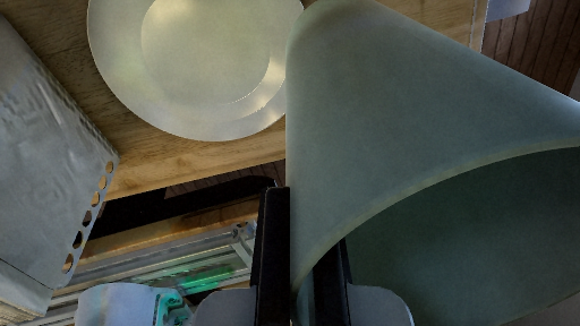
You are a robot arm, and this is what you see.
- camera-to-spot at (348,298) distance: 6.8 centimeters
- camera distance the spot at (280,50) minus the spot at (551,97): 22.1 centimeters
- range to the spot at (521,285): 10.5 centimeters
- camera distance the spot at (485,312) minus the spot at (471,70): 3.7 centimeters
- real distance the spot at (280,50) to the spot at (348,298): 24.8 centimeters
- depth to the spot at (129,240): 54.8 centimeters
